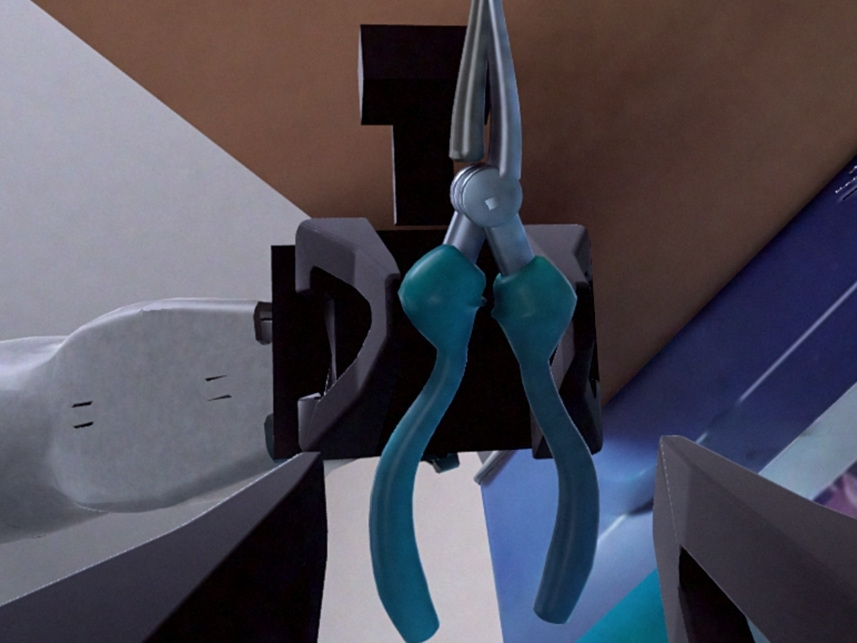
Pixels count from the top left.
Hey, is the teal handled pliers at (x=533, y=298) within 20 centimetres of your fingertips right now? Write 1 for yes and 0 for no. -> 1
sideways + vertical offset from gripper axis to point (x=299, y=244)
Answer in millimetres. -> Left: 50 millimetres; down: 29 millimetres
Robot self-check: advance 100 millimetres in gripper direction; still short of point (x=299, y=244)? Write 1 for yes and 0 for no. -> 1
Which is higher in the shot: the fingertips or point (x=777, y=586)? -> The fingertips
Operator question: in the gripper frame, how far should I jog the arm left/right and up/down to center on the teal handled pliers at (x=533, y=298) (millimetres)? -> Right: 11 millimetres; down: 15 millimetres
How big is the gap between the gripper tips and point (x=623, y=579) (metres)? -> 0.412 metres
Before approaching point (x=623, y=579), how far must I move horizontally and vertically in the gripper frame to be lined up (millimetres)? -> Right: 75 millimetres; down: 266 millimetres
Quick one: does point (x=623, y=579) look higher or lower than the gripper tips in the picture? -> Lower
